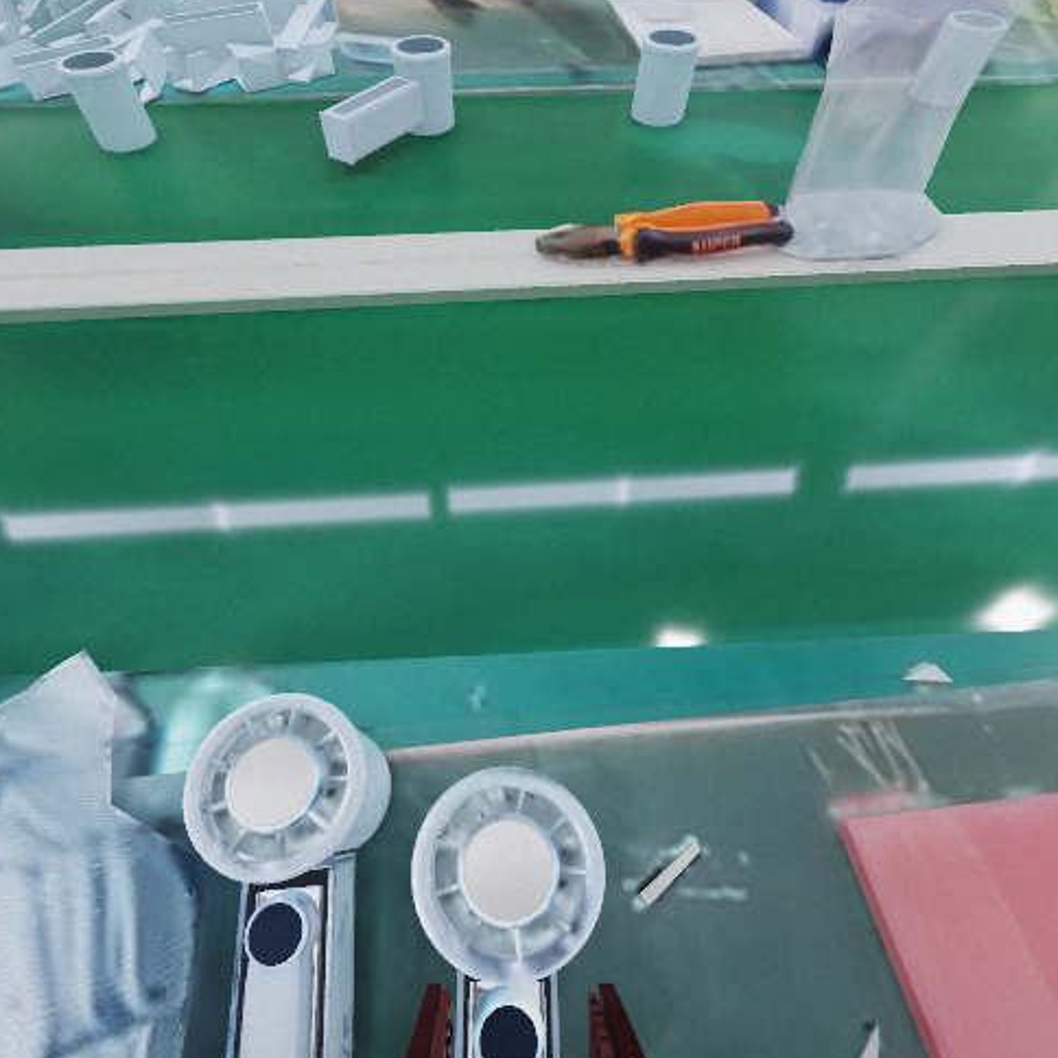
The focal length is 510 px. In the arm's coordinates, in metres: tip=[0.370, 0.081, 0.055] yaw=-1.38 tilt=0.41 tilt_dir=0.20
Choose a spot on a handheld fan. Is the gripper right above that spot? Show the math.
Handheld fan: pixel (287, 823)
Going straight down, the gripper lands at: (519, 1021)
Error right in the picture: about -0.068 m
Error up in the picture: about 0.048 m
Picture right, in the arm's axes = (cos(yaw), sin(yaw)) = (cos(-1.38), sin(-1.38)) = (0.190, -0.982)
Picture up, in the arm's axes = (-sin(yaw), cos(yaw)) = (0.982, 0.190)
Move = error right * picture right + error up * picture up = -0.068 * (0.190, -0.982) + 0.048 * (0.982, 0.190) = (0.034, 0.076) m
New position = tip + move = (0.370, 0.081) + (0.034, 0.076) = (0.404, 0.157) m
Distance to move = sqrt(0.034^2 + 0.076^2) = 0.083 m
Lined up (within 0.02 m)? 0.083 >= 0.02, so no
